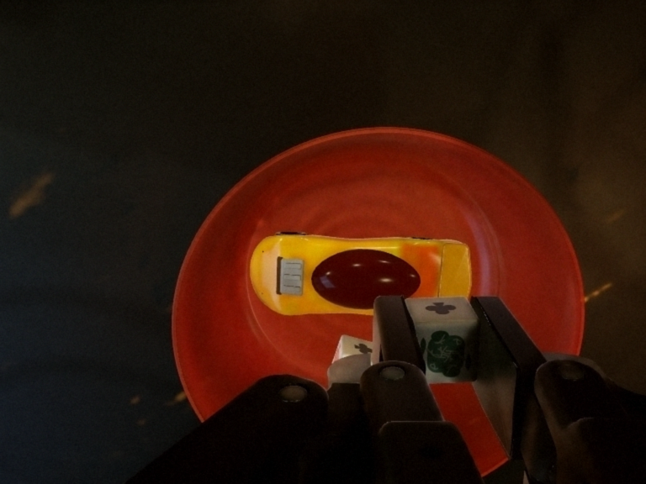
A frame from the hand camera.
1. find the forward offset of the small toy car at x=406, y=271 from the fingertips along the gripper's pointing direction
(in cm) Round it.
6
